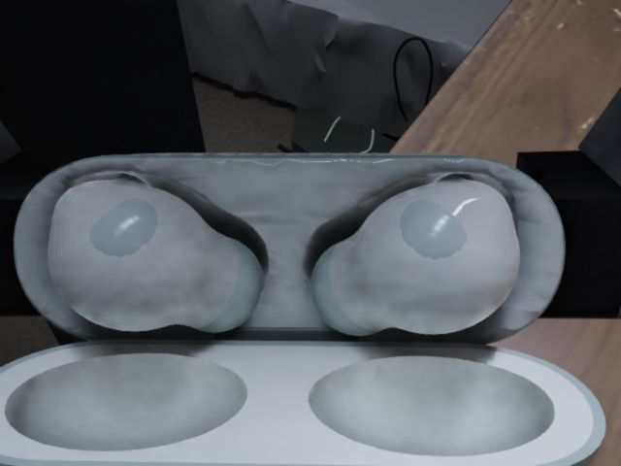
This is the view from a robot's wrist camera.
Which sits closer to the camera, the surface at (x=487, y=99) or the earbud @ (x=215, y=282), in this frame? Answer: The earbud @ (x=215, y=282).
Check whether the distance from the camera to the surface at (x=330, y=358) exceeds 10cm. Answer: No.
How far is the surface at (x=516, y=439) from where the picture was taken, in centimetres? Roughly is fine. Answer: 7cm.
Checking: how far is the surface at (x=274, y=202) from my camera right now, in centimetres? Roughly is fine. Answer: 7cm.
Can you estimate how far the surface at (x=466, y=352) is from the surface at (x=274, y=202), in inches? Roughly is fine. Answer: 1in.
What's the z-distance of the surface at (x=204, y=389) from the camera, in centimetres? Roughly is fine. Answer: 7cm.
